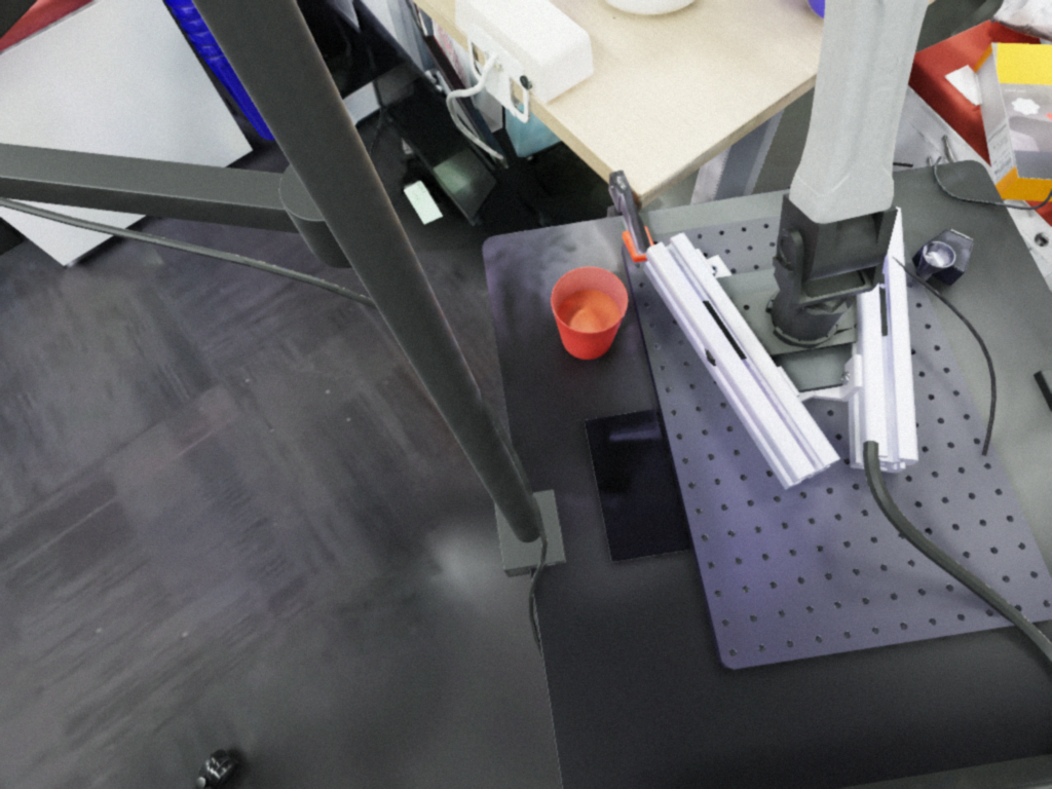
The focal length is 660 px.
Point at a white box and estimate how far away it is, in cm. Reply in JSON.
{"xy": [545, 33], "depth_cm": 78.1}
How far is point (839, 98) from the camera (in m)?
0.476
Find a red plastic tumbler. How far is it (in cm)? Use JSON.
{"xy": [601, 305], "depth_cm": 67.8}
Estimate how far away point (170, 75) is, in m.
1.468
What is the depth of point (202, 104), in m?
1.566
